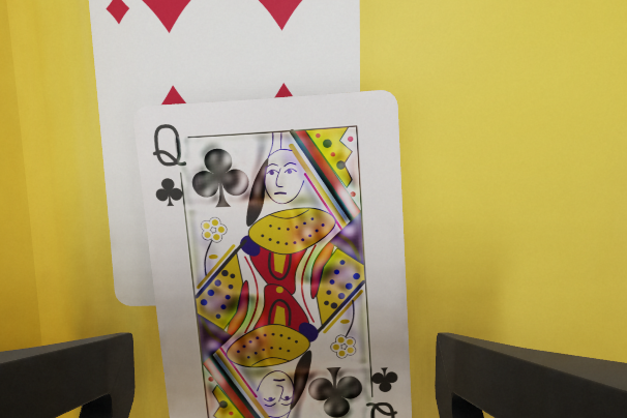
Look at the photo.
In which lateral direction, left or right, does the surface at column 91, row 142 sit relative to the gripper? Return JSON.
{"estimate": "left"}

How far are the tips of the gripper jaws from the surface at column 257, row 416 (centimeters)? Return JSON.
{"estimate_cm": 2}

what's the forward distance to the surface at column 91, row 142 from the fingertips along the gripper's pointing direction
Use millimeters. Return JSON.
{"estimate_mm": 6}

